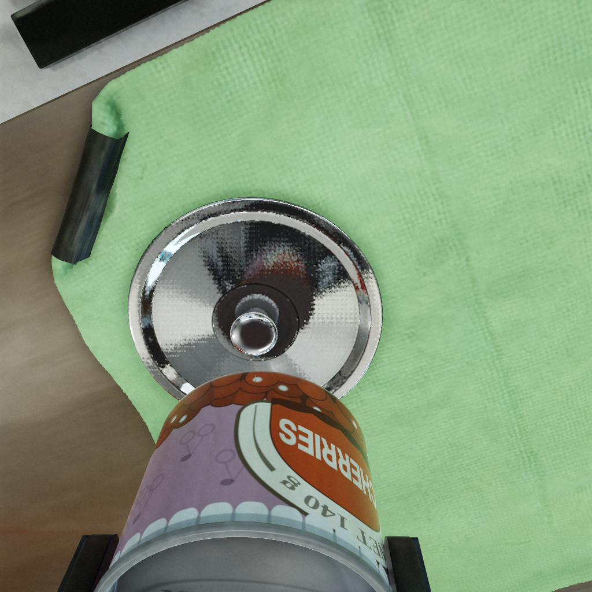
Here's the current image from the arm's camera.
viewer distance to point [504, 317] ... 20.5 centimetres.
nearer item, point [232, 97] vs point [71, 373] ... Point [232, 97].
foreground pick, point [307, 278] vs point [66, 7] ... Point [307, 278].
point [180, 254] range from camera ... 19.2 centimetres.
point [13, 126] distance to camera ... 17.7 centimetres.
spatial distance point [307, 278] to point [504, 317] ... 8.0 centimetres.
